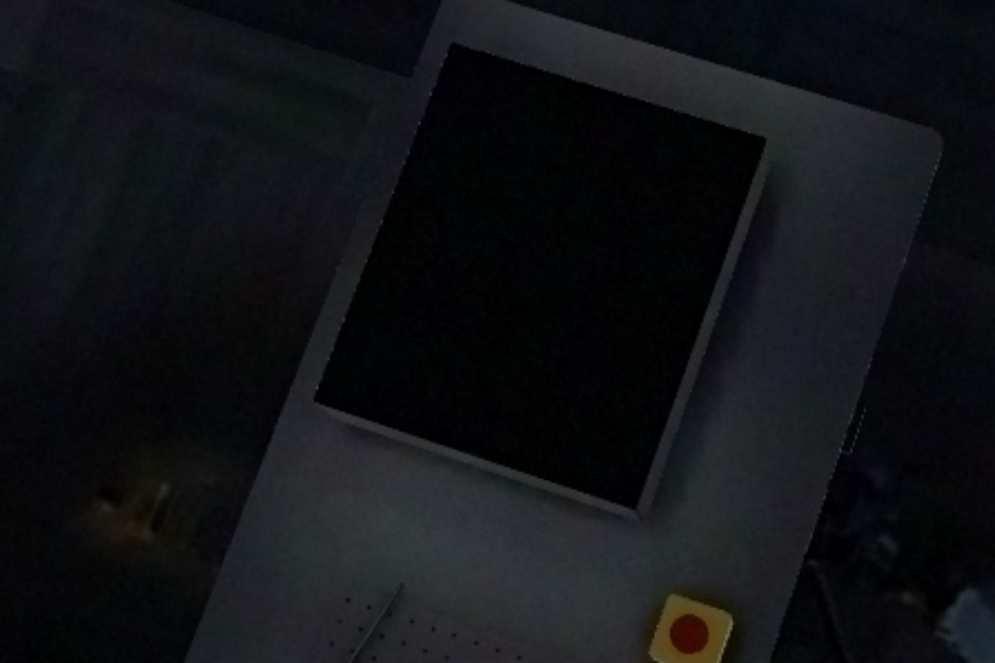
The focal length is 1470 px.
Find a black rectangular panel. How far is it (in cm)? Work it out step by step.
Location: (493, 308)
Opposite edges: (476, 466), (609, 90)
Apparent span = √((609 - 476)² + (466 - 90)²) = 399 px
Real span ≈ 42.8 cm
Distance = focal length × real span / apparent span = 1470 × 42.8 / 399 = 157.7 cm
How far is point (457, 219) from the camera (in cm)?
155.4
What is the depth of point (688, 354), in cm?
151.7
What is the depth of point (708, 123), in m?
1.552
